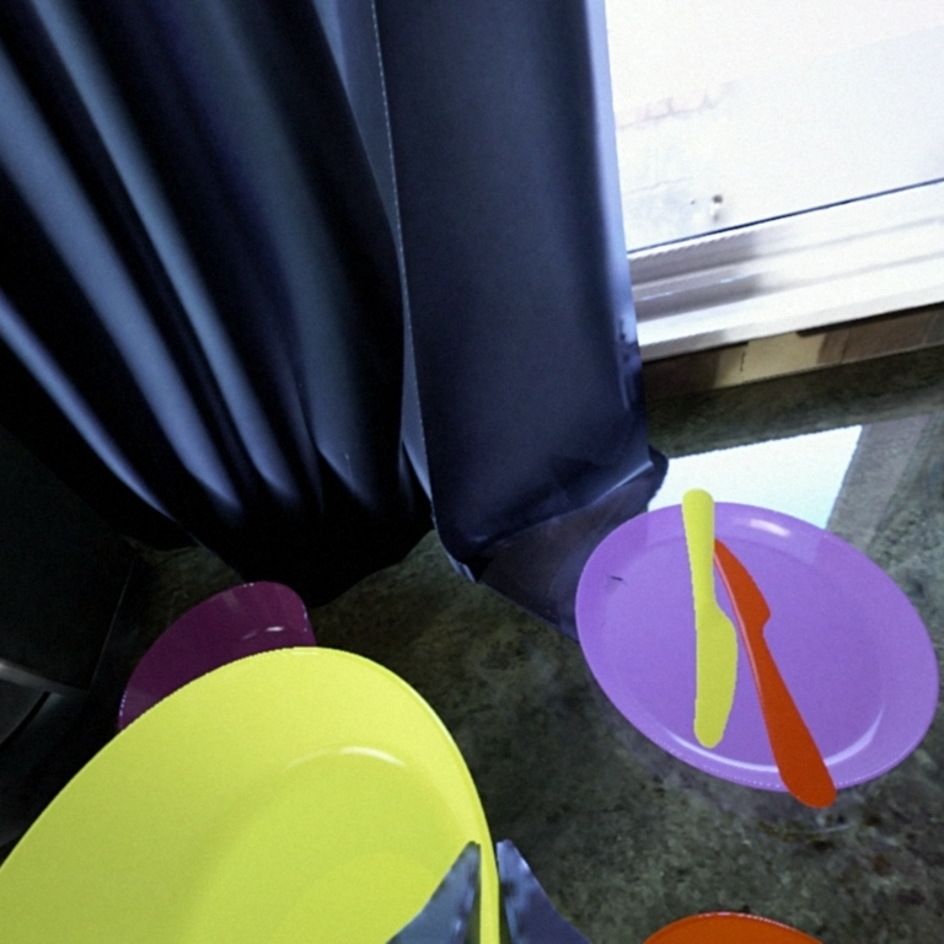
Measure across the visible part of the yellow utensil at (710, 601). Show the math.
True span ≈ 16.4 cm
Endpoints: (704, 489), (719, 742)
Span in pixels = sqrt((719 - 704)^2 + (742 - 489)^2) = 253 px
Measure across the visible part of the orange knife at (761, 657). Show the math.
True span ≈ 16.7 cm
Endpoints: (718, 539), (817, 807)
Span in pixels = sqrt((817 - 718)^2 + (807 - 539)^2) = 286 px
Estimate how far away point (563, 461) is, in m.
0.340
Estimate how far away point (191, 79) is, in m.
0.281
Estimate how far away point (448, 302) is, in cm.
28.6
